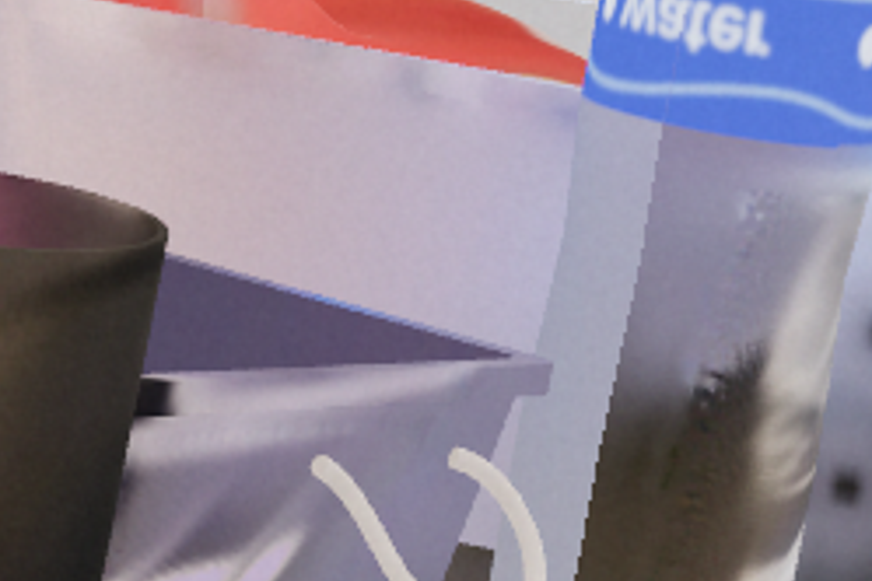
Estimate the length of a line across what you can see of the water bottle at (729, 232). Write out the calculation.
Physical span ~ 6.4 cm
Edges: (567, 202), (850, 256)
Apparent span = sqrt((850 - 567)**2 + (256 - 202)**2) = 288 px
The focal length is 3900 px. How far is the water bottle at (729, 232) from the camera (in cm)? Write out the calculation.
Distance from the camera = focal length * physical span / apparent span = 3900 * 6.4 / 288 = 86.7 cm
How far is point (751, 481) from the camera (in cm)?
85.4
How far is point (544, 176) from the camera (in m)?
0.924
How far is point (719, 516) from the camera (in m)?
0.853
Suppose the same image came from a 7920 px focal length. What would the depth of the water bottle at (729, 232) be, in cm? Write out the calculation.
Distance from the camera = focal length * physical span / apparent span = 7920 * 6.4 / 288 = 176.0 cm
